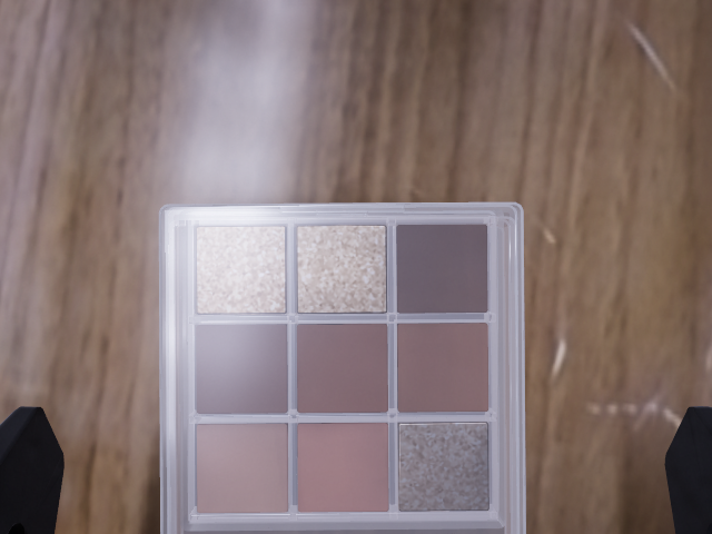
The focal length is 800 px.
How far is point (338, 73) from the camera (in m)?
0.163
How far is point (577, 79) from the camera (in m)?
0.163
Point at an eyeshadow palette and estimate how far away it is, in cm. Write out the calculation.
Pixel: (385, 373)
Opposite edges: (159, 362), (525, 362)
Size in the image = 525 - 159 = 366 px
True size ≈ 6.8 cm
Depth = focal length * true size / size in the image = 800 * 6.8 / 366 = 14.9 cm
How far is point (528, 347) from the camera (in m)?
0.163
